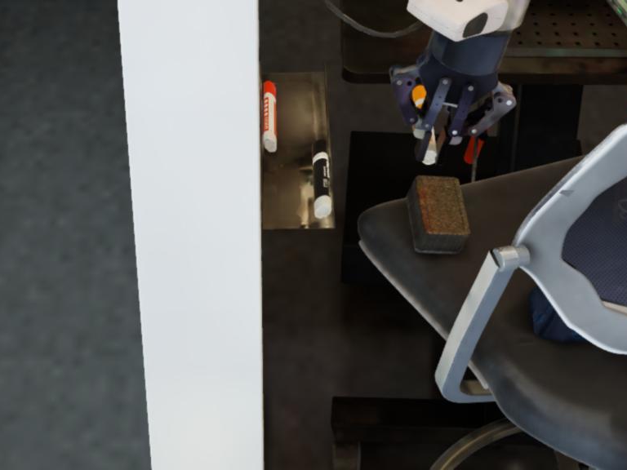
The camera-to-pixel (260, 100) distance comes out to 179 cm.
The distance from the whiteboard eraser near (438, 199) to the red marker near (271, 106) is 23 cm.
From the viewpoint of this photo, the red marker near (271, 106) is 177 cm away.
